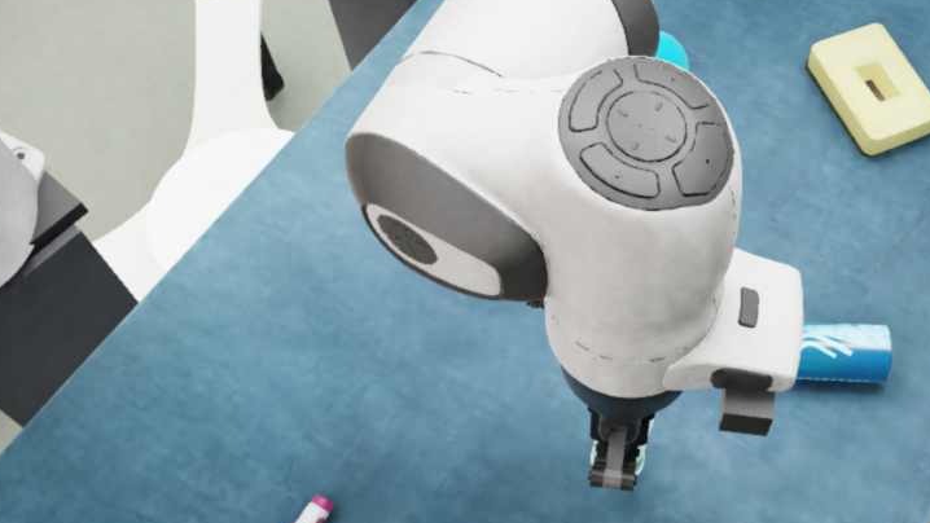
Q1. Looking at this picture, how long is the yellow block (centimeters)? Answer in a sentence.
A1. From one end to the other, the yellow block is roughly 11.2 cm.

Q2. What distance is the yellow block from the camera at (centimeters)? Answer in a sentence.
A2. The range from the camera to the yellow block is 98.5 cm.

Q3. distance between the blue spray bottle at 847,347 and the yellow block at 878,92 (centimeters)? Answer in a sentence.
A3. Taking depth into account, the blue spray bottle at 847,347 and the yellow block at 878,92 are 26.3 cm apart.

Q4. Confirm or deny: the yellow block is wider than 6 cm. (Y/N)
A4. Y.

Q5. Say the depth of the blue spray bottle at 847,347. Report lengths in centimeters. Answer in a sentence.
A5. Along the camera's viewing axis, the blue spray bottle at 847,347 is 82.9 cm out.

